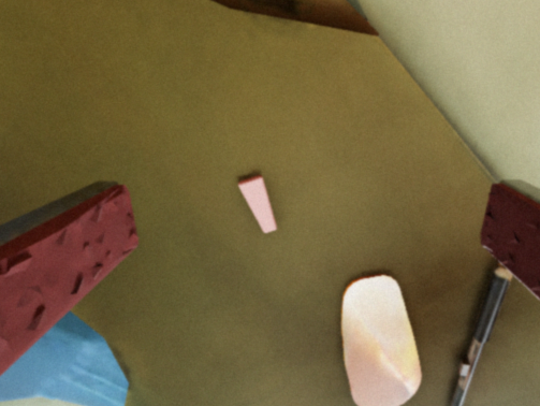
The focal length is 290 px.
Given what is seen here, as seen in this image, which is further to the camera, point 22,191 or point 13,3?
point 22,191

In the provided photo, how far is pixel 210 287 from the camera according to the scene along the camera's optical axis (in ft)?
0.637

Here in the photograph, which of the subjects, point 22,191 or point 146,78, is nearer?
point 146,78

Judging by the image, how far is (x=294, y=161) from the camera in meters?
0.160

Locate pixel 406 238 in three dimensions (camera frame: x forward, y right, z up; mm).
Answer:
(183, 91, -23)

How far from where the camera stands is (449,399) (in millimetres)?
242

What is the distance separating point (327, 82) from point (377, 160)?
0.172ft

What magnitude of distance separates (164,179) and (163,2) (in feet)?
0.280

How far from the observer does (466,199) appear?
17.2 centimetres

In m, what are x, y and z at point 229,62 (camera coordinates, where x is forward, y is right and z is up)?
(0.141, -0.018, 0.069)

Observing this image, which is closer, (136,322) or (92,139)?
(92,139)

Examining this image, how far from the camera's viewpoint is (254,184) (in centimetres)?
16.2

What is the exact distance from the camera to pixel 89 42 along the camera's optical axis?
5.75 inches

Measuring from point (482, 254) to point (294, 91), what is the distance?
0.171m

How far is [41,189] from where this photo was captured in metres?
0.175

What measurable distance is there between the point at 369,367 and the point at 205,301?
12.6cm

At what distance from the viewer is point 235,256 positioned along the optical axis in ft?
0.607
